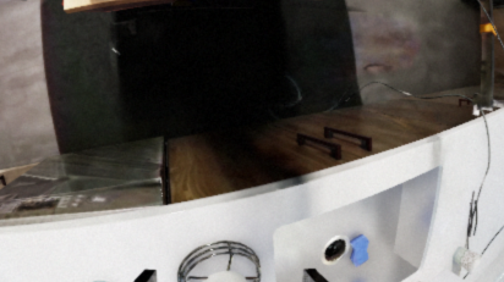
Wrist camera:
Suppose you drive the end effector forward by 60cm. Would you still come up short of the black wire paper towel stand at column 255, row 260?
no
The point at column 327, row 178 within 90cm of the fingers' ends?
yes
how far in front of the tool tip is the point at column 149, row 265, along the approach
I need it in cm.
31.6cm
teleop check: sideways distance from claw to the black wire paper towel stand at column 255, row 260? I need it in cm.
right: 5.2cm
right of the claw: the point at column 149, row 265?
no
